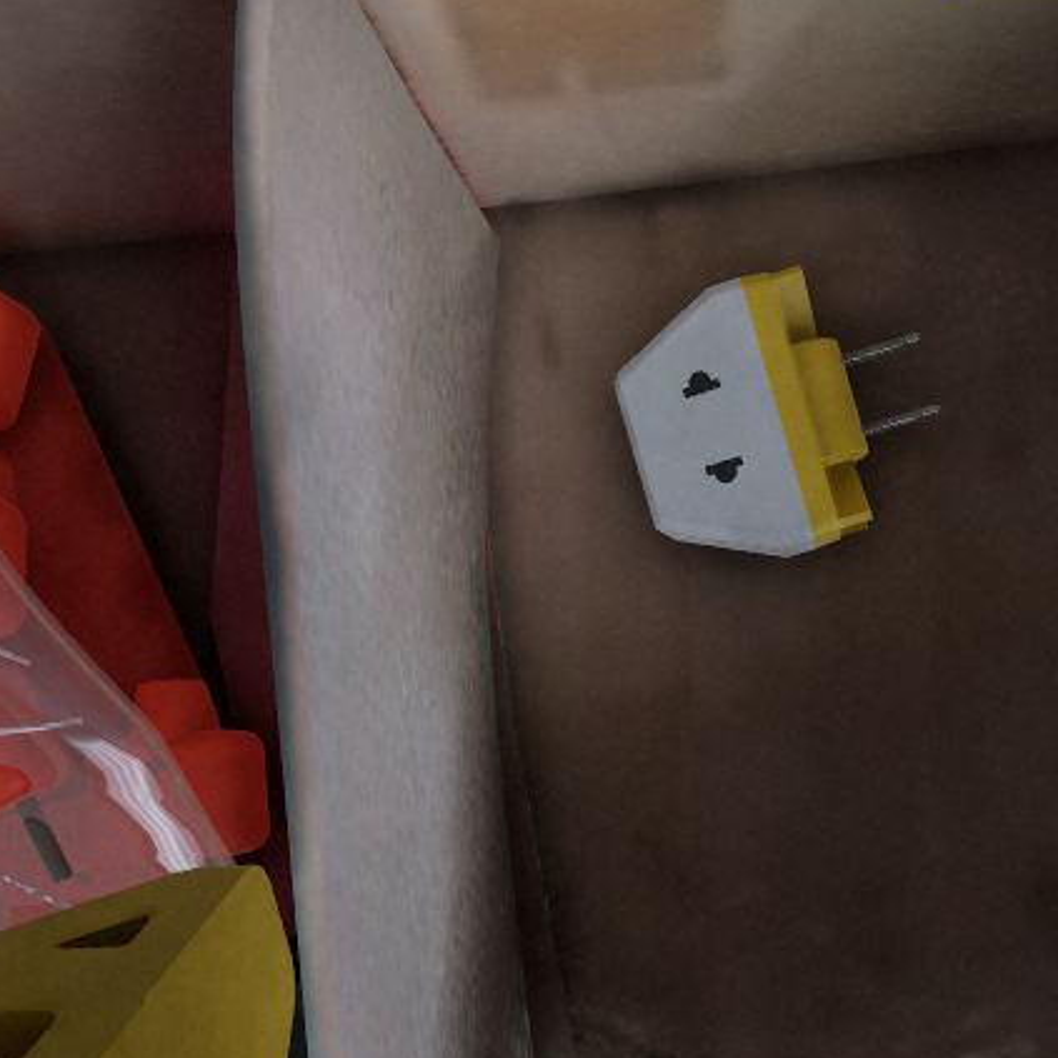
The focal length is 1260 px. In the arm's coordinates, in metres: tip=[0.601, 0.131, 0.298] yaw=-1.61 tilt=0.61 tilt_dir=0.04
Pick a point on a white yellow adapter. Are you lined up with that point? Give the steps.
White yellow adapter: at (734, 376)
Where the gripper would land if it went straight down: (732, 721)
Gap right in the picture ~ 0.001 m
Gap up in the picture ~ 0.074 m
Picture right, in the arm's axes = (cos(yaw), sin(yaw)) = (cos(-1.61), sin(-1.61)) = (-0.039, -0.999)
Picture up, in the arm's axes = (-sin(yaw), cos(yaw)) = (0.999, -0.039)
Move = gap right * picture right + gap up * picture up = 0.001 * (-0.039, -0.999) + 0.074 * (0.999, -0.039) = (0.074, -0.004) m
New position = tip + move = (0.601, 0.131) + (0.074, -0.004) = (0.675, 0.127) m
Length of the move = sqrt(0.074**2 + (-0.004)**2) = 0.074 m
Lined up (within 0.02 m)? 0.074 >= 0.02, so no
